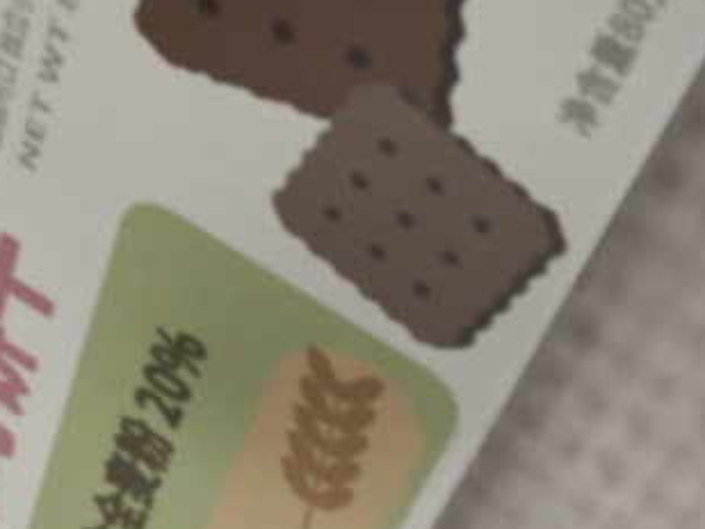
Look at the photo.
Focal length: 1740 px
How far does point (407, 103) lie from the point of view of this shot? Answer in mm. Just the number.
168
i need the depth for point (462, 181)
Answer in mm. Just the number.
170
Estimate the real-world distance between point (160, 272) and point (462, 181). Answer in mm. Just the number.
41
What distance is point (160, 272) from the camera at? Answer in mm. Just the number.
195
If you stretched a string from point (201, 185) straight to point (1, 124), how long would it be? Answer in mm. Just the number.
26
